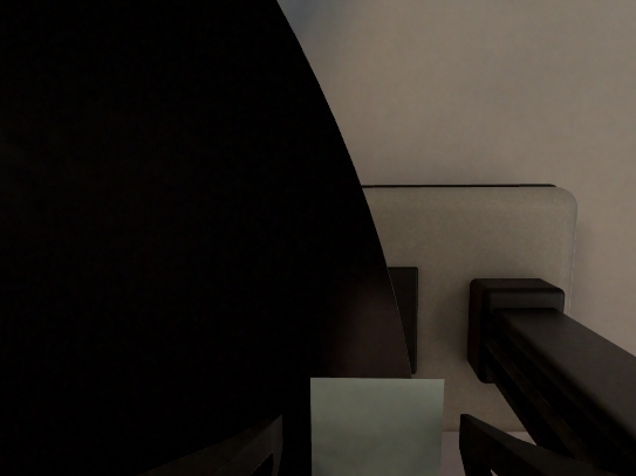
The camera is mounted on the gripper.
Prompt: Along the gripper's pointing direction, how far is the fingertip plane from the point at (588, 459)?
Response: 150 millimeters

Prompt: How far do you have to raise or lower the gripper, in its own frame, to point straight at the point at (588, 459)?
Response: 132 millimeters down

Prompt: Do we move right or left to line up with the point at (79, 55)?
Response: left

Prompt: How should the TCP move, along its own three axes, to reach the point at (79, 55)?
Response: 98 millimeters to the left, then 134 millimeters up, then 5 millimeters forward

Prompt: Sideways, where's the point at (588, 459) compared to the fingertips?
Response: 185 millimeters to the right

